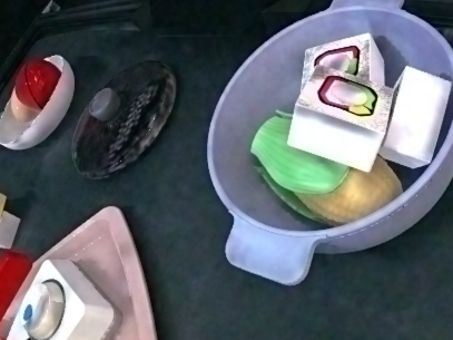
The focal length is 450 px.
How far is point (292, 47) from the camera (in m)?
0.23
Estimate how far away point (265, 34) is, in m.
0.29
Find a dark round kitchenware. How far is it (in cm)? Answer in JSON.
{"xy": [149, 100], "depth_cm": 33.2}
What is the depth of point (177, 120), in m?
0.33
